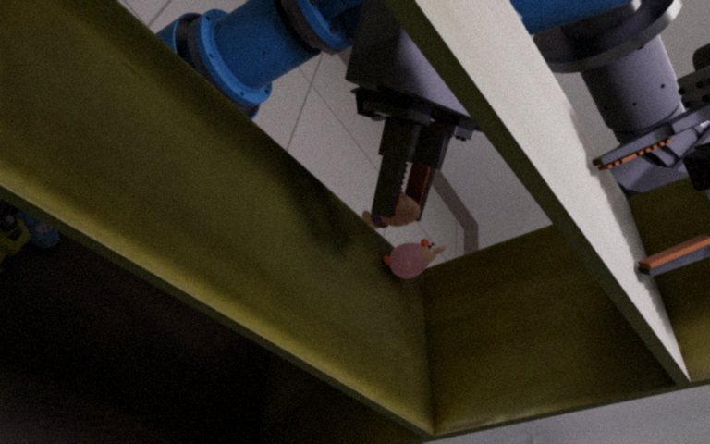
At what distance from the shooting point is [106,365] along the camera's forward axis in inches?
17.84

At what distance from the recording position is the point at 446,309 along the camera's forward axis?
1.677 feet

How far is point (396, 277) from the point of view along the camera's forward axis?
19.84 inches

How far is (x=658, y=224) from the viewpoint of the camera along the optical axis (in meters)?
0.443

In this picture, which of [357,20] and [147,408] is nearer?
[147,408]

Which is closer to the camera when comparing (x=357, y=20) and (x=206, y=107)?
(x=206, y=107)

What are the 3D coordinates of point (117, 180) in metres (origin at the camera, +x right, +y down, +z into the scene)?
(-0.110, -0.019, 0.296)

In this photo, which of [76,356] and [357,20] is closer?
[76,356]

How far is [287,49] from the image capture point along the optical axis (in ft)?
2.550

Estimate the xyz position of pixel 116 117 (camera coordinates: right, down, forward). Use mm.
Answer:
(-116, -51, 311)

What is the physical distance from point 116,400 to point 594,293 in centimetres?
34.3

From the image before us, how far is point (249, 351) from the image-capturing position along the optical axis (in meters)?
0.582

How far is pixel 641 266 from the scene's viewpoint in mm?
359

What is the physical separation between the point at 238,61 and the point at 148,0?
49.25 inches

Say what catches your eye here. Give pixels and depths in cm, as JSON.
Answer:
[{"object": "small pink animal toy", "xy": [420, 258], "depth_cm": 48.6}]

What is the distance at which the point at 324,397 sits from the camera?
0.536 m

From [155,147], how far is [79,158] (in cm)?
4.9

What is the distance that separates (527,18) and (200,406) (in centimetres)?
49.7
